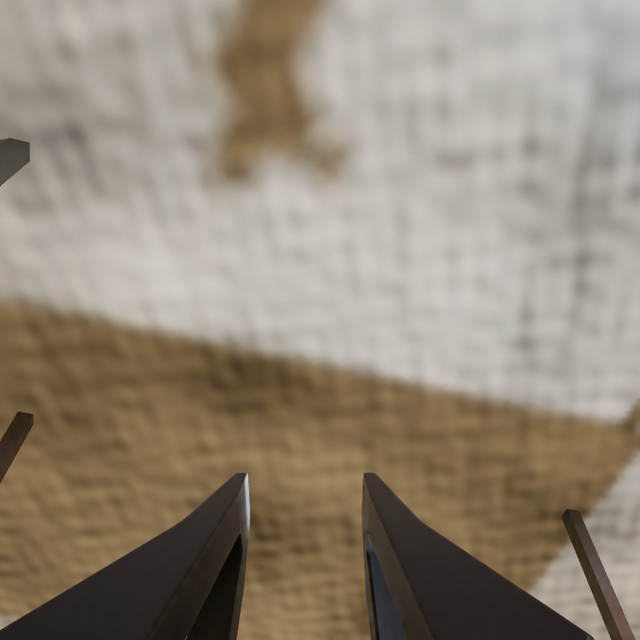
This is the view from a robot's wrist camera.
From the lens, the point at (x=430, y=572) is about 0.087 m away.
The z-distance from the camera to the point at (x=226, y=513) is 0.113 m.
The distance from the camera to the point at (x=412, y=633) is 0.082 m.
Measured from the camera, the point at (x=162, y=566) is 0.089 m away.
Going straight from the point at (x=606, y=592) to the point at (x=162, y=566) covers 1.777 m.
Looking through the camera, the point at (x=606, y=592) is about 1.545 m away.
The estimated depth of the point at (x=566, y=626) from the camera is 0.072 m.
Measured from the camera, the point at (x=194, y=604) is 0.091 m away.
